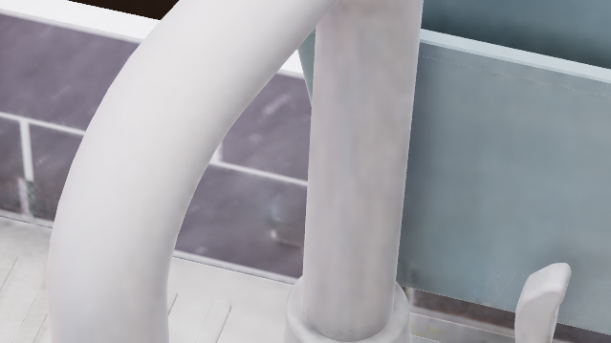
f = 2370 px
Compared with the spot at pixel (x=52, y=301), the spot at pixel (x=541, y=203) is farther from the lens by 15.2 centimetres.
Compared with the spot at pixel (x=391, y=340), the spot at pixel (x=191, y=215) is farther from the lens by 9.9 centimetres.
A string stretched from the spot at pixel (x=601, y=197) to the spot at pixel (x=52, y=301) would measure 19.6 centimetres.
